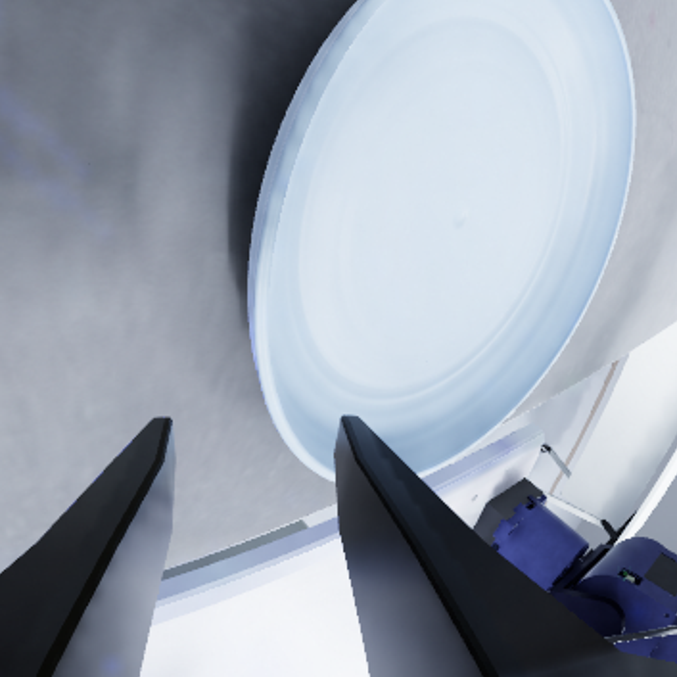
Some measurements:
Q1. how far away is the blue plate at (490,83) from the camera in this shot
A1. Around 6.5 inches

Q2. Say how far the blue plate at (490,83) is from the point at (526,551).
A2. Around 11.5 inches

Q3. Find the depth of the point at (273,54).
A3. Around 4.7 inches

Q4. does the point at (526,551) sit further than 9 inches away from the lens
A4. Yep

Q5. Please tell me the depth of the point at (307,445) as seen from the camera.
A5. Around 6.4 inches

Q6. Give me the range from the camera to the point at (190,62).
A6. Around 4.2 inches

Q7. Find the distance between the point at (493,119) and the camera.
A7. Around 6.9 inches

